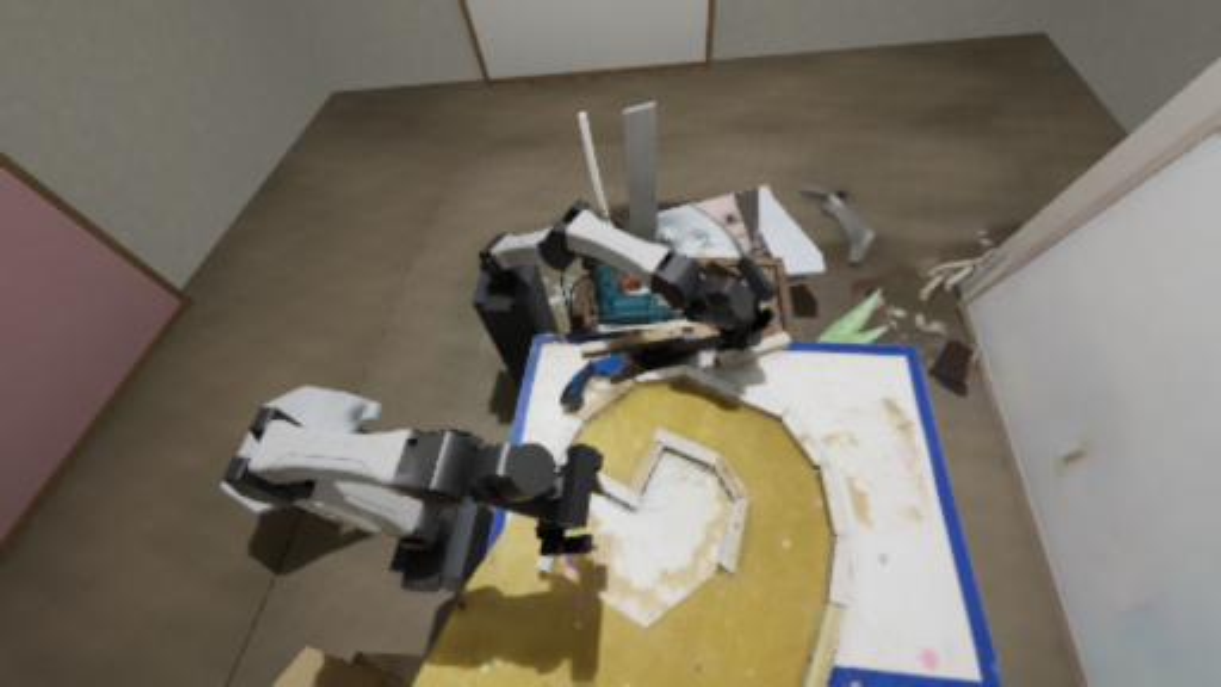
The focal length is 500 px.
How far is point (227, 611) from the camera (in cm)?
156.1
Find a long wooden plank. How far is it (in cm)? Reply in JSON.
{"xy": [664, 335], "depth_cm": 111.9}
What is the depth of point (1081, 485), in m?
1.222
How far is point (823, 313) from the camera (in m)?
1.900
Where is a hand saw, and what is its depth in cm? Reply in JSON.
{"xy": [623, 363], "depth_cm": 108.4}
